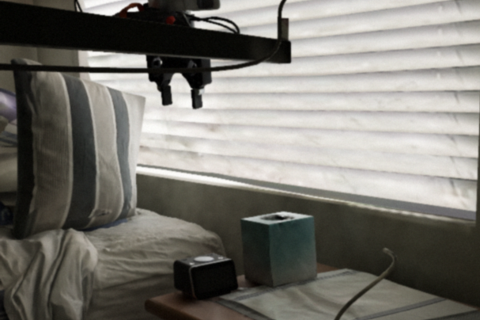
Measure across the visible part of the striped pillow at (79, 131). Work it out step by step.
Real size ≈ 40.6 cm
Endpoints: (79, 78), (79, 229)
Size in the image = 229 - 78 = 151 px
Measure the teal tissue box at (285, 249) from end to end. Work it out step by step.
Real size ≈ 15.4 cm
Endpoints: (242, 252), (315, 247)
Size in the image = √((315 - 242)² + (252 - 247)²) = 73 px
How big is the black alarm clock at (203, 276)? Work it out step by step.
Real size ≈ 12.4 cm
Endpoints: (174, 282), (235, 271)
Size in the image = √((235 - 174)² + (282 - 271)²) = 62 px
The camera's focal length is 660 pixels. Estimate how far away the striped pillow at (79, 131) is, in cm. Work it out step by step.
Distance = focal length × real size / size in the image = 660 × 40.6 / 151 = 177.5 cm
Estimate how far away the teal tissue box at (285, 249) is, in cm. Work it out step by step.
Distance = focal length × real size / size in the image = 660 × 15.4 / 73 = 139.2 cm
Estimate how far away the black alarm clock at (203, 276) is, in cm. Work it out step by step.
Distance = focal length × real size / size in the image = 660 × 12.4 / 62 = 132.0 cm
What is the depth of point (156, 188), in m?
2.219
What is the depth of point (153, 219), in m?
1.890
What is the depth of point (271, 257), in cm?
132.4
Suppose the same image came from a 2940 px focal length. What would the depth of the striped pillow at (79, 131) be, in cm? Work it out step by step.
Distance = focal length × real size / size in the image = 2940 × 40.6 / 151 = 790.5 cm
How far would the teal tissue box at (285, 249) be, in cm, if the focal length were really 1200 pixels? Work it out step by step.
Distance = focal length × real size / size in the image = 1200 × 15.4 / 73 = 253.2 cm
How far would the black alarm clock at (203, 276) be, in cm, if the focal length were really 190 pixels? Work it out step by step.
Distance = focal length × real size / size in the image = 190 × 12.4 / 62 = 38.0 cm
